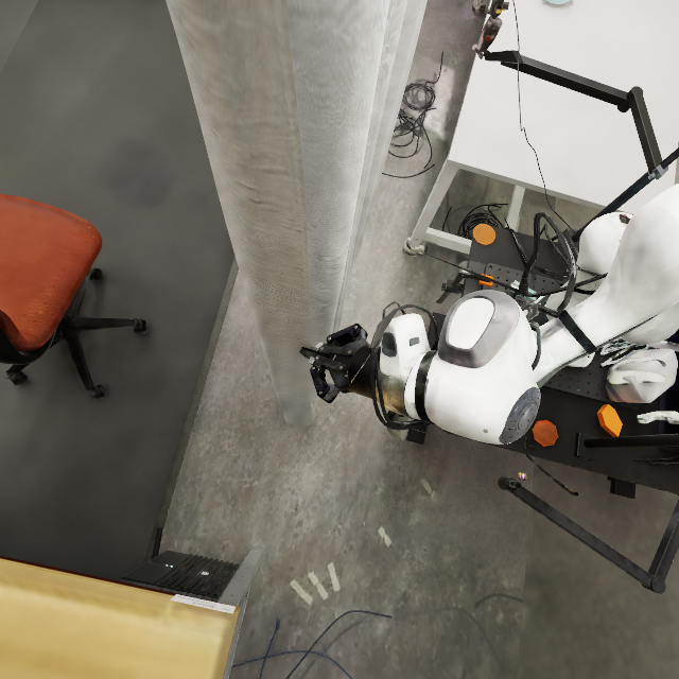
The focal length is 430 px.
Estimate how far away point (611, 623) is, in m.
1.775
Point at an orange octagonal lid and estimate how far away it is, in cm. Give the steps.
Pixel: (541, 436)
Edge pixels: (542, 420), (547, 445)
Apparent size = sqrt((547 - 542)^2 + (445 - 420)^2) = 25 px
Physical size: about 6.3 cm
Distance = focal length * physical size / apparent size = 430 * 6.3 / 25 = 108.4 cm
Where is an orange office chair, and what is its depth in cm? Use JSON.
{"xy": [29, 296], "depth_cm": 141.8}
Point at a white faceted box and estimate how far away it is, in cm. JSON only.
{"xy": [645, 366], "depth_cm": 105.5}
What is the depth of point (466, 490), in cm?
187.8
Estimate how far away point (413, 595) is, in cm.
175.7
